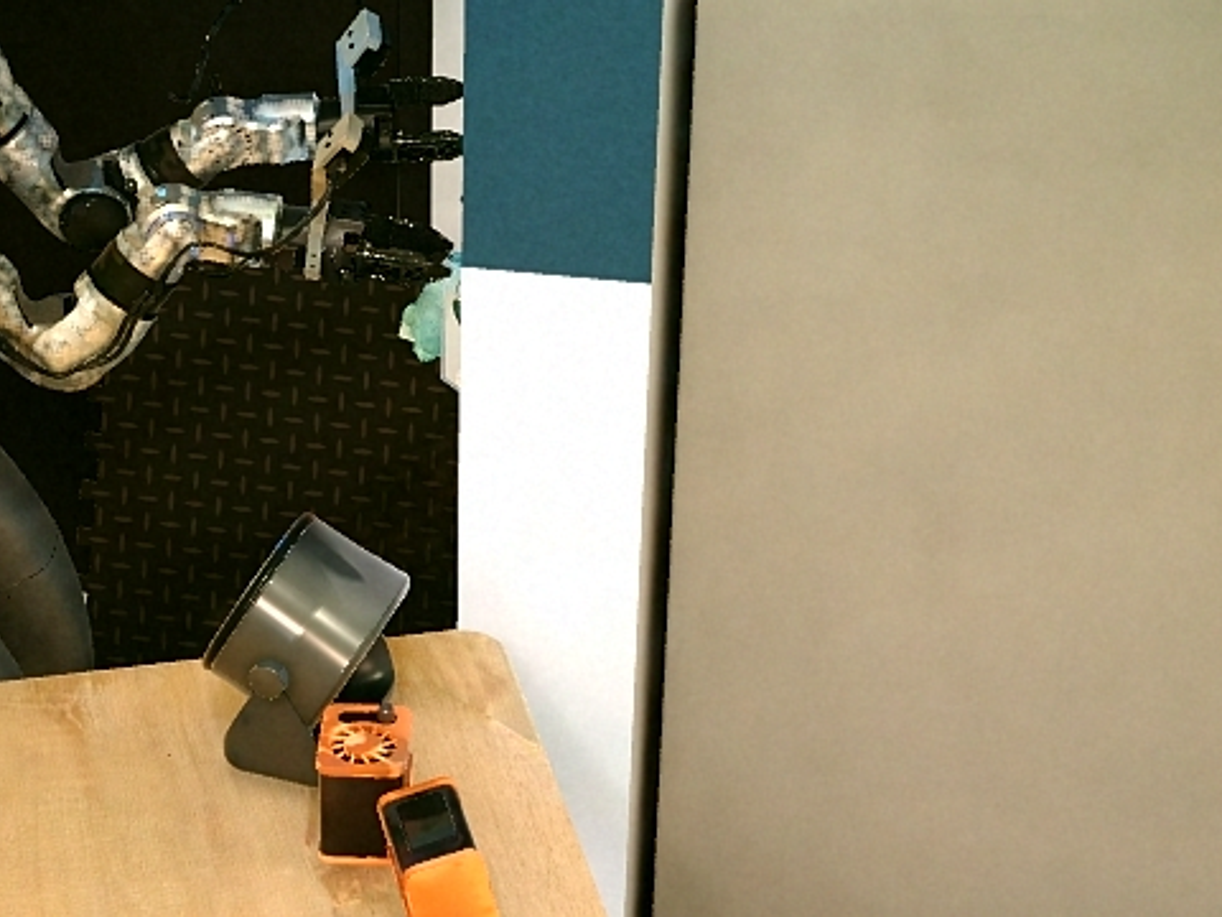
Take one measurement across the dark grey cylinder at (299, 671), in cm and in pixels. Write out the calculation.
True size ≈ 19.7 cm
Edges: (235, 768), (376, 557)
Size in the image = √((376 − 235)² + (768 − 557)²) = 254 px
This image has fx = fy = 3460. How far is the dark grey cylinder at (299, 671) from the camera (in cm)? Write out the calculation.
Depth = focal length × true size / size in the image = 3460 × 19.7 / 254 = 268.4 cm
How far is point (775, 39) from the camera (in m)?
2.586
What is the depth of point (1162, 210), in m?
2.626
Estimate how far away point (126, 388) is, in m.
3.921
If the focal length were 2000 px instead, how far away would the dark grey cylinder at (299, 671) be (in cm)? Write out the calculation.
Depth = focal length × true size / size in the image = 2000 × 19.7 / 254 = 155.1 cm
